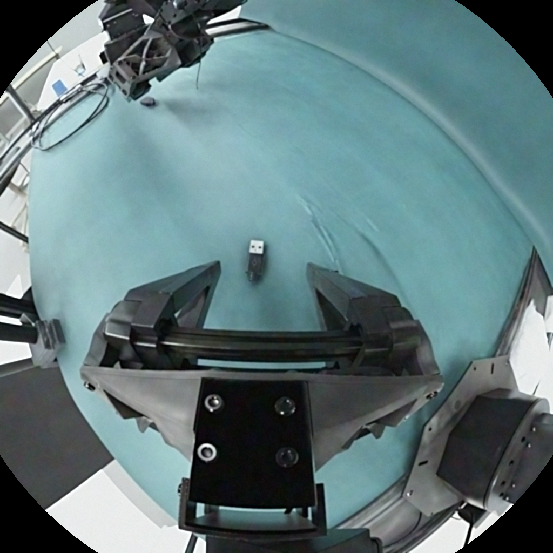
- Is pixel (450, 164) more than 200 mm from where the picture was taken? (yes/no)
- Yes.
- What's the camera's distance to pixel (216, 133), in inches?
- Roughly 10 in from the viewpoint.
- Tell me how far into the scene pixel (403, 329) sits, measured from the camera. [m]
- Depth: 0.08 m.
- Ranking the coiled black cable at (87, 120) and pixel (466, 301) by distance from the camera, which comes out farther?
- The coiled black cable at (87, 120) is the farther one.
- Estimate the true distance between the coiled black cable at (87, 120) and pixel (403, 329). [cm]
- 53 cm or so.
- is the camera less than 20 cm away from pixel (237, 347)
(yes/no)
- Yes.
